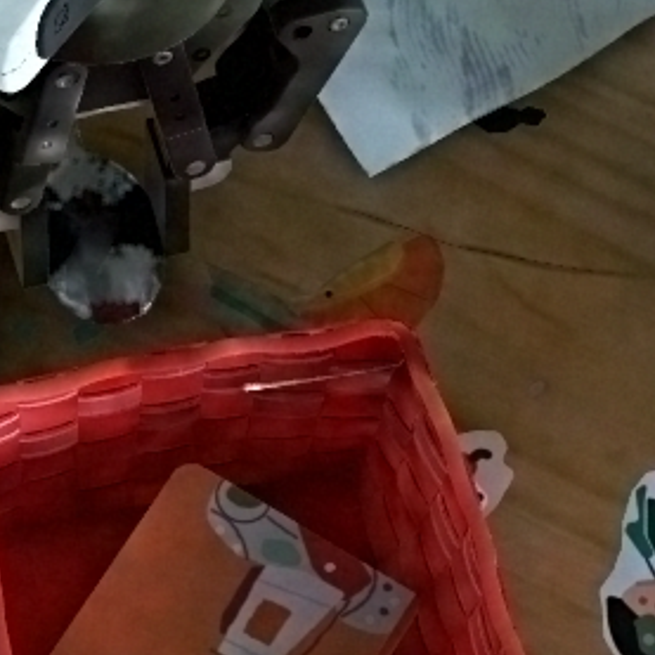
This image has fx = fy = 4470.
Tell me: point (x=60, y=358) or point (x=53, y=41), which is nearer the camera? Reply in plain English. Point (x=53, y=41) is in front.
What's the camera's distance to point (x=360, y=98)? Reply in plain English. 123.8 cm, roughly.
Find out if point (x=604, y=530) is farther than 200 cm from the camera No
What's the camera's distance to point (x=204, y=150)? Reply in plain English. Somewhere near 116.3 cm.
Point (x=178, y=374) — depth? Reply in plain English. It's 113.5 cm away.
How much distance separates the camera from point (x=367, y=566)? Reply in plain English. Roughly 115.1 cm.
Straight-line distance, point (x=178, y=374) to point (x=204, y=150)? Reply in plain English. About 6.5 cm apart.
